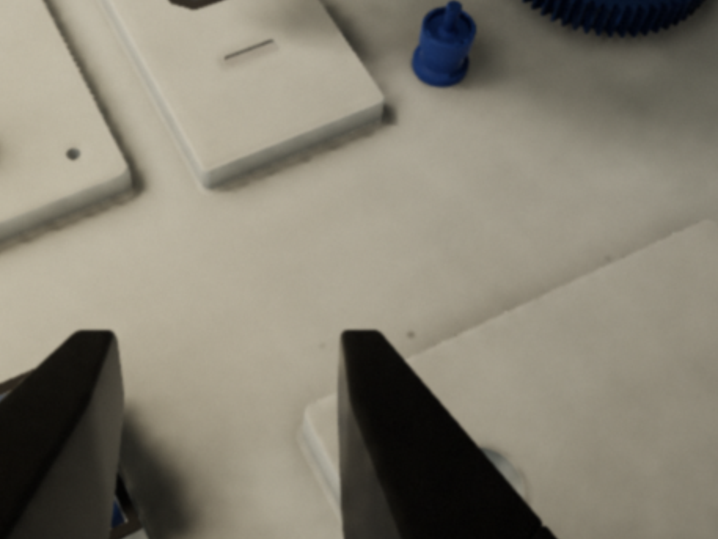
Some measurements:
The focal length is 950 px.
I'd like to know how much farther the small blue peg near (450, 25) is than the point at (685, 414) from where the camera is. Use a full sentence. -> From the camera, the small blue peg near (450, 25) is more distant than the point at (685, 414) by 4.0 centimeters.
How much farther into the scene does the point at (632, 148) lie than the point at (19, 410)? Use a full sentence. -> The front-to-back separation from the point at (19, 410) back to the point at (632, 148) is 16.8 centimeters.
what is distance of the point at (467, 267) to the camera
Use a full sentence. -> The depth of the point at (467, 267) is 22.8 centimeters.
